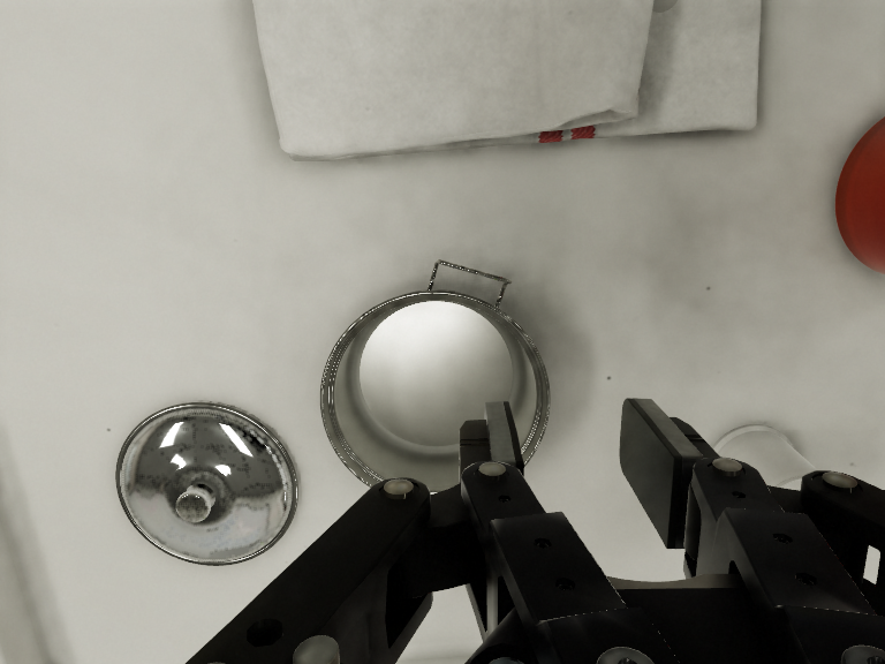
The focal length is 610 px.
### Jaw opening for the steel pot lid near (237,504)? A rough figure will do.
approximately 9 centimetres

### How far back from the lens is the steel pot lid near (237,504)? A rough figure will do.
approximately 31 centimetres

